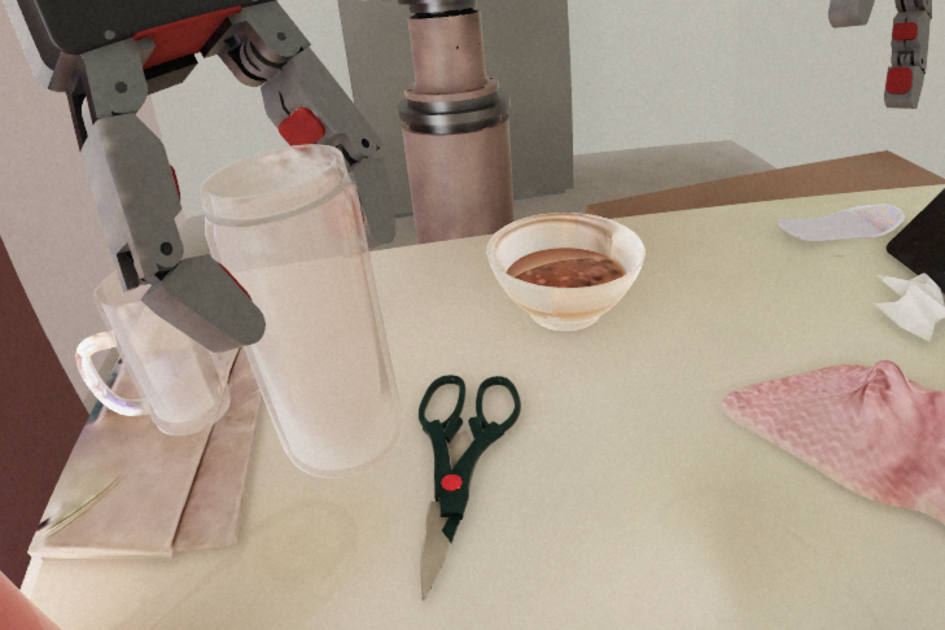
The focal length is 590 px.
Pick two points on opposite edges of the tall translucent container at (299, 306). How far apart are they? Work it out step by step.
True size ≈ 18.7 cm
Edge pixels: (268, 150), (335, 478)
Size in the image = √((335 − 268)² + (478 − 150)²) = 335 px
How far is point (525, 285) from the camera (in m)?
0.489
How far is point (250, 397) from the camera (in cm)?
50.6
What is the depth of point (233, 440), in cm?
46.1
